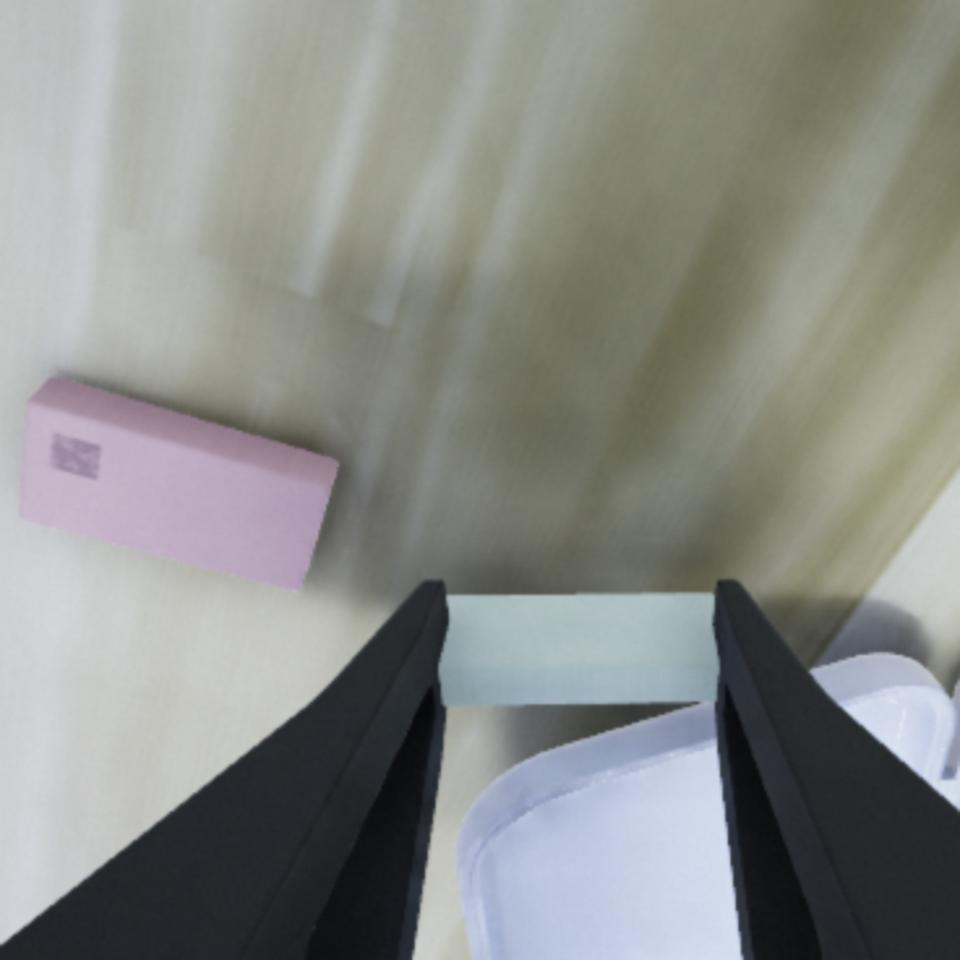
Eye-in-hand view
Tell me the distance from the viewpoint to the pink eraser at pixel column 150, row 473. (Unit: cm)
14.2 cm.
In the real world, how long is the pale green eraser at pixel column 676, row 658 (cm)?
3.9 cm.
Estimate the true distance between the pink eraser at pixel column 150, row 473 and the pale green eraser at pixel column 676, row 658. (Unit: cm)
8.4 cm.
